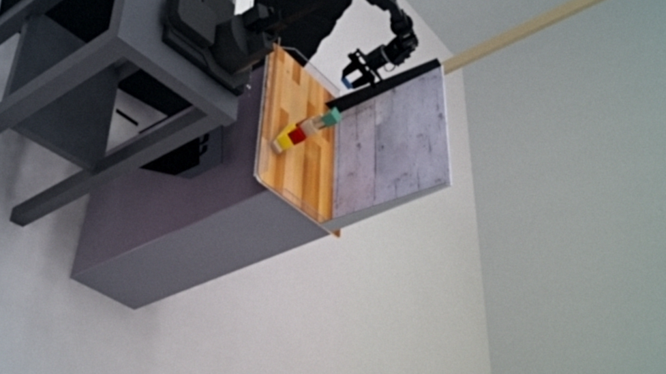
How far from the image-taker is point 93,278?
2051mm

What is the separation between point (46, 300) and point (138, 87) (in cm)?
76.0

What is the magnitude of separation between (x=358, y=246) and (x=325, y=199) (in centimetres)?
146.9

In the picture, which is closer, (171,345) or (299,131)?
(299,131)

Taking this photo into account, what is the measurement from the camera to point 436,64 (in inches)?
73.42

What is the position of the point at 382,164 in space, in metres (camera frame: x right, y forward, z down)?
(0.112, 1.824, -0.051)

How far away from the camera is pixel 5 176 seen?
78.63 inches

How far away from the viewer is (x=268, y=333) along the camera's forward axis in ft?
8.608

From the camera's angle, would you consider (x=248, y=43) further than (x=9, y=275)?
No

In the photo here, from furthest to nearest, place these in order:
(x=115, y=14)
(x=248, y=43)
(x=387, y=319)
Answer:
1. (x=387, y=319)
2. (x=248, y=43)
3. (x=115, y=14)

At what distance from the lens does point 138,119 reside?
2466mm

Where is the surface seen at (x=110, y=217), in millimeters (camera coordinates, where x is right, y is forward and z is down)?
(-577, 2063, 79)

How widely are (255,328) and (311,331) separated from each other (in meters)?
0.306

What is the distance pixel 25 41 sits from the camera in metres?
1.769

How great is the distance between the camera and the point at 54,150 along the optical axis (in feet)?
5.736

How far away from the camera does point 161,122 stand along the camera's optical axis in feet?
7.021

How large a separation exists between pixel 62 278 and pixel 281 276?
919 millimetres

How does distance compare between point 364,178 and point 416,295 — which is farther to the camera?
point 416,295

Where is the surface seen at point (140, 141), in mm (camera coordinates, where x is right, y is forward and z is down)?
(-421, 1740, -100)

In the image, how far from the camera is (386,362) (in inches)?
124.22

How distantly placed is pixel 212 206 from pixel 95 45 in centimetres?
47.9

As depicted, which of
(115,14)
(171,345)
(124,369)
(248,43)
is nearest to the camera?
(115,14)

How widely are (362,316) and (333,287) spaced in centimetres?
19.6
